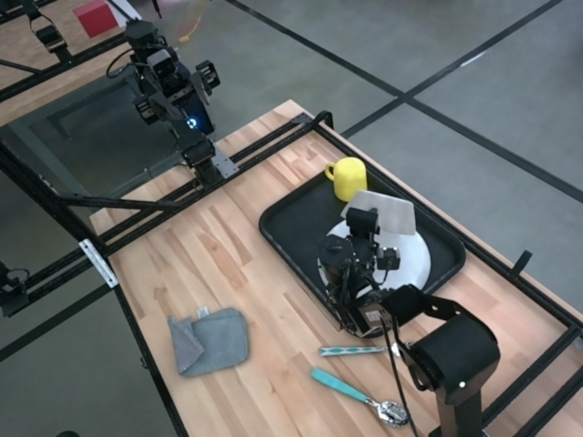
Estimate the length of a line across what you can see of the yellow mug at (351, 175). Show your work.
Actual size ≈ 9.1 cm
Opposite edges: (334, 184), (364, 169)
Size in the image = sqrt((364 - 334)^2 + (184 - 169)^2) = 34 px
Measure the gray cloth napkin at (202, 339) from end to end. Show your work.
Actual size ≈ 16.2 cm
Opposite edges: (173, 346), (246, 330)
Size in the image = sqrt((246 - 173)^2 + (346 - 330)^2) = 75 px
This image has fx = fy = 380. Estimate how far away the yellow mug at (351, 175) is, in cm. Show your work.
Depth = focal length * actual size / size in the image = 380 * 9.1 / 34 = 101.7 cm
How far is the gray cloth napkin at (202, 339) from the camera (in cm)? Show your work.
Depth = focal length * actual size / size in the image = 380 * 16.2 / 75 = 82.1 cm
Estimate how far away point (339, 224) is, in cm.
96.0
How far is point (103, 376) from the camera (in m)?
1.739
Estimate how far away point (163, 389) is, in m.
0.826
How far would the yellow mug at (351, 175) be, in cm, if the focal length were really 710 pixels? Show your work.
Depth = focal length * actual size / size in the image = 710 * 9.1 / 34 = 190.0 cm
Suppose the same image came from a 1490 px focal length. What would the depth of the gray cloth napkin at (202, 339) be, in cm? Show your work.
Depth = focal length * actual size / size in the image = 1490 * 16.2 / 75 = 321.8 cm
